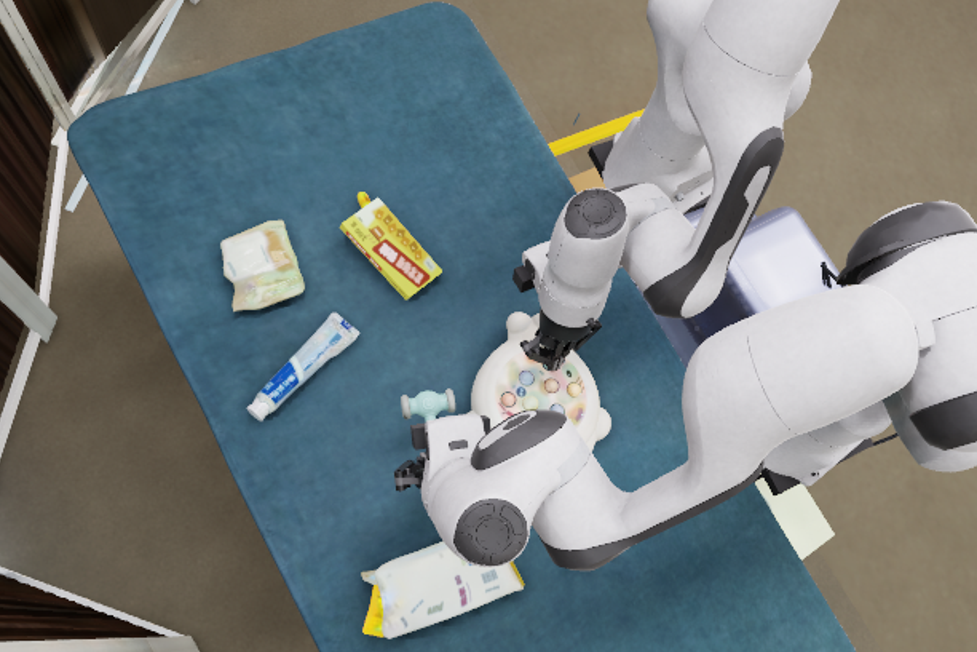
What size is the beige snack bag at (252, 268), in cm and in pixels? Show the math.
Actual size ~ 10.6 cm
Edge pixels: (227, 277), (295, 254)
Size in the image = sqrt((295 - 227)**2 + (277 - 254)**2) = 72 px
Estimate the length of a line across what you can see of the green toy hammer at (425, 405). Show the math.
Actual size ~ 7.2 cm
Edge pixels: (402, 409), (454, 402)
Size in the image = sqrt((454 - 402)**2 + (409 - 402)**2) = 52 px
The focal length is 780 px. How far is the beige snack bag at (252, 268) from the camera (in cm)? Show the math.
Distance = focal length * actual size / size in the image = 780 * 10.6 / 72 = 114.8 cm
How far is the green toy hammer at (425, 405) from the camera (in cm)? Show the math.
Distance = focal length * actual size / size in the image = 780 * 7.2 / 52 = 108.0 cm
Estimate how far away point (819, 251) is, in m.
1.38
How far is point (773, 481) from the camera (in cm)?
124.3
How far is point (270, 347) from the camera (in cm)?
116.7
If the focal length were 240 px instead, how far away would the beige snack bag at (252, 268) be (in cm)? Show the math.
Distance = focal length * actual size / size in the image = 240 * 10.6 / 72 = 35.3 cm
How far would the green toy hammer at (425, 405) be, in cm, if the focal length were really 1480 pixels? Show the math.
Distance = focal length * actual size / size in the image = 1480 * 7.2 / 52 = 204.9 cm
